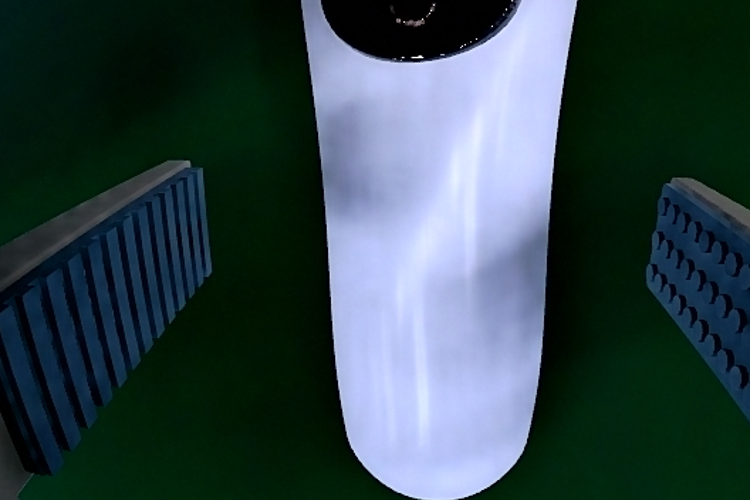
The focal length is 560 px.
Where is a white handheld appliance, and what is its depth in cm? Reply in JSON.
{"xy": [395, 33], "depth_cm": 9.5}
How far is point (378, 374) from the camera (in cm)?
10.4
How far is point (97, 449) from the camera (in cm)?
15.5
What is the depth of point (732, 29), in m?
0.14
